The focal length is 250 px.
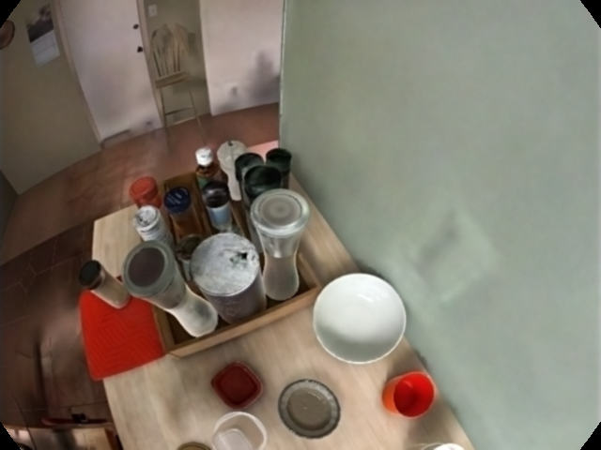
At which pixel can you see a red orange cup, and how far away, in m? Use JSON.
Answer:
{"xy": [411, 397], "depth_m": 0.307}

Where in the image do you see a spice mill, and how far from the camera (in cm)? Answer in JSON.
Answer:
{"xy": [194, 314], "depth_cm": 29.7}

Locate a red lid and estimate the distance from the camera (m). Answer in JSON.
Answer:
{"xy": [236, 382], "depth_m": 0.313}

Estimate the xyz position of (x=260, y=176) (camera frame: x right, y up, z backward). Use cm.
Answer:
(-5.2, 6.3, -31.5)

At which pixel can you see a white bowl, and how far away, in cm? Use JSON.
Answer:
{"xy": [365, 301], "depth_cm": 39.7}

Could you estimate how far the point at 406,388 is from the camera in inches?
12.49

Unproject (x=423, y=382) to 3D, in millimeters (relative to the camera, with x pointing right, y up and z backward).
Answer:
(190, -244, -297)

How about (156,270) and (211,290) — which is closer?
(156,270)

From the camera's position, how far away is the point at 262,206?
0.869 ft

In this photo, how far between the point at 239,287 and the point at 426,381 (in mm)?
310

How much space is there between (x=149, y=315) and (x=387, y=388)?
16.15 inches

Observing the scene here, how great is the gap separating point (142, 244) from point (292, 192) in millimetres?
177

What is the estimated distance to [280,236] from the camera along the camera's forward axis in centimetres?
24.6

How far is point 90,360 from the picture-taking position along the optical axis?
0.28 m

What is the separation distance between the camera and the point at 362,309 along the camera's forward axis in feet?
1.28

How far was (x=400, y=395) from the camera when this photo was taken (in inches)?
12.24

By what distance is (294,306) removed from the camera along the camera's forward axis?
37.1 cm

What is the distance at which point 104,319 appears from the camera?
0.34m

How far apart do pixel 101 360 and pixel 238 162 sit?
17.24 inches

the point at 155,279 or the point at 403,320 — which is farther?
the point at 403,320

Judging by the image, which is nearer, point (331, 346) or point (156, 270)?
point (156, 270)

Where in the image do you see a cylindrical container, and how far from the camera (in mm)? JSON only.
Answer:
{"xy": [221, 263], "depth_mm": 276}
